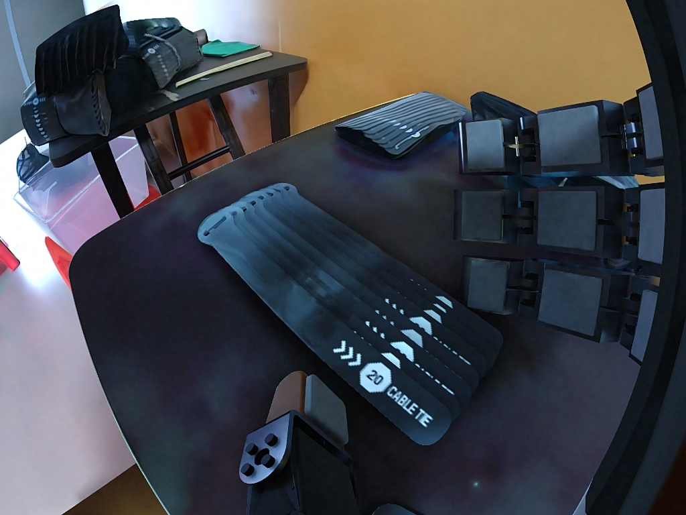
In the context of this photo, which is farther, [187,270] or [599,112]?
[187,270]

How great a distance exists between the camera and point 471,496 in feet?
0.374

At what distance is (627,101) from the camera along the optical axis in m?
0.089

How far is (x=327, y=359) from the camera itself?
0.484 feet

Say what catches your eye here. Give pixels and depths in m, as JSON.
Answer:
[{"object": "green cloth", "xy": [232, 49], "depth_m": 0.616}, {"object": "grey strips", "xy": [300, 316], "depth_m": 0.164}, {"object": "pale yellow stick", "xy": [197, 77], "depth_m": 0.469}]

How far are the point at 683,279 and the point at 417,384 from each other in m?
0.113

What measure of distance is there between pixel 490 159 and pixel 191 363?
189 millimetres

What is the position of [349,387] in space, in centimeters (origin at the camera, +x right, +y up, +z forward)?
(0.3, -6.4, 15.2)

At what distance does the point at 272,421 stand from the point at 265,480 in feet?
0.078

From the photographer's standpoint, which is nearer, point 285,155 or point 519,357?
point 519,357

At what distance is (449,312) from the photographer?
6.45 inches

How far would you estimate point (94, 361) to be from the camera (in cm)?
14.8

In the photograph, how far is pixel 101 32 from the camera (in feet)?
0.830

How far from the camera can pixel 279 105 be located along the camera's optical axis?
22.61 inches

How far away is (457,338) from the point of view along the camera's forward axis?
0.493 ft

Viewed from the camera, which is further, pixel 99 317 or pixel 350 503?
pixel 99 317

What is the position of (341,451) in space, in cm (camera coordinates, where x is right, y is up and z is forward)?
(0.0, -7.0, 10.3)

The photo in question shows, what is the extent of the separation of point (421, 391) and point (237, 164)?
9.62 inches
